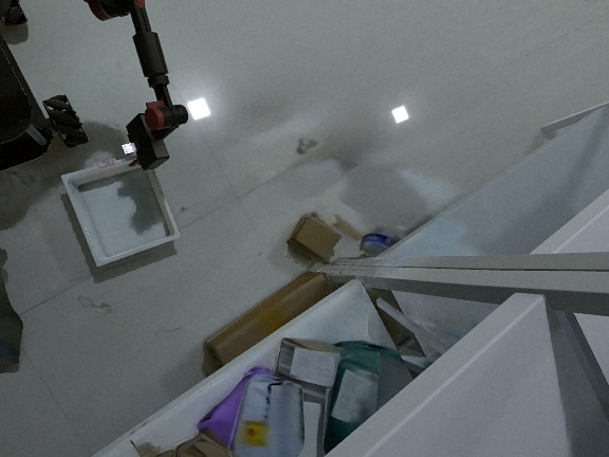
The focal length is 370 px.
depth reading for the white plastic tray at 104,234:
1187 mm
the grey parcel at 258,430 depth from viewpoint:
876 mm
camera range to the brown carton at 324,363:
946 mm
